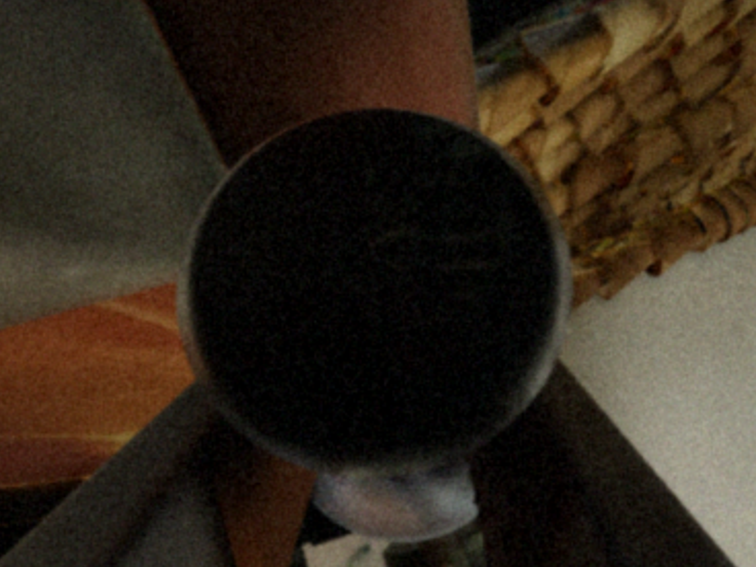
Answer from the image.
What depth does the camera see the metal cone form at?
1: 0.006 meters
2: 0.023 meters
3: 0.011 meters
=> 2
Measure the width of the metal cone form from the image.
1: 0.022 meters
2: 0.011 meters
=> 1
